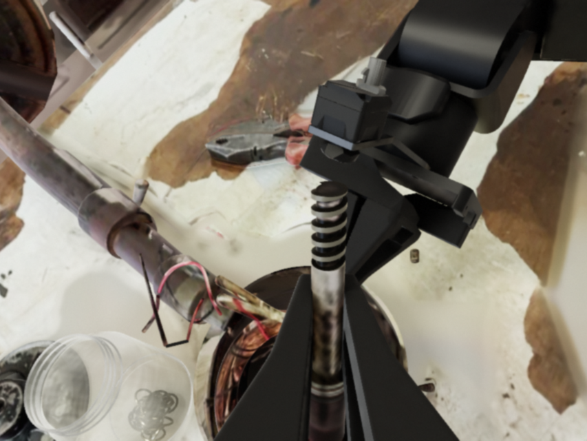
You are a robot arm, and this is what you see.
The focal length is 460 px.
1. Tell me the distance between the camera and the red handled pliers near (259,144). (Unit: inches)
18.7 inches
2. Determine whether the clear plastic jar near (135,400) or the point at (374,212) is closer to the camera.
the point at (374,212)
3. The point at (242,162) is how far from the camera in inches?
18.6 inches
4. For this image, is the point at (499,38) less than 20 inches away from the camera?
yep
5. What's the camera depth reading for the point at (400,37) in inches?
10.9 inches
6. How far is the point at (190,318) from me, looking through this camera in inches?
13.9 inches
